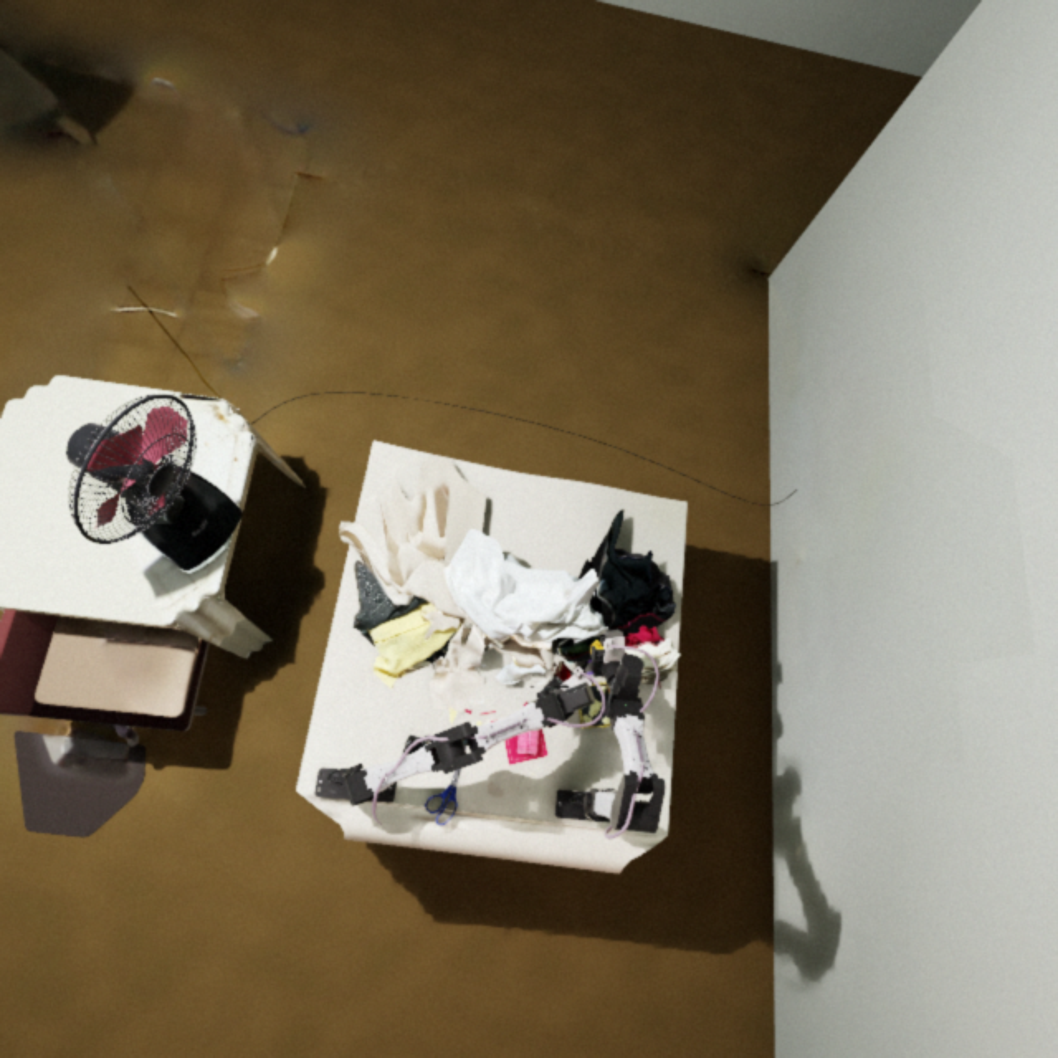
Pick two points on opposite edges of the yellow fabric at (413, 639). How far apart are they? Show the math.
Real size ≈ 13.5 cm
Endpoints: (397, 618), (427, 657)
Size in pixels = √((427 − 397)² + (657 − 618)²) = 49 px
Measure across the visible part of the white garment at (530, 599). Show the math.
Real size ≈ 44.8 cm
Endpoints: (444, 570), (604, 625)
Size in pixels = √((604 − 444)² + (625 − 570)²) = 169 px
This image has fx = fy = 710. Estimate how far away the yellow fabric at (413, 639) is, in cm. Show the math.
Distance from the camera = focal length × real size / size in pixels = 710 × 13.5 / 49 = 195.6 cm
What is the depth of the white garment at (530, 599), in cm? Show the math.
Distance from the camera = focal length × real size / size in pixels = 710 × 44.8 / 169 = 188.2 cm
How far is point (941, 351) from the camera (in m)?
2.105
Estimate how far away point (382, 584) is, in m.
1.870
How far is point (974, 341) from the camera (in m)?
1.974
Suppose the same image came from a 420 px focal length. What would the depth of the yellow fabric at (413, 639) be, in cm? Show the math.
Distance from the camera = focal length × real size / size in pixels = 420 × 13.5 / 49 = 115.7 cm
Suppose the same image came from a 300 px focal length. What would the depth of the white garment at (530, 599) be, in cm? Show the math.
Distance from the camera = focal length × real size / size in pixels = 300 × 44.8 / 169 = 79.5 cm
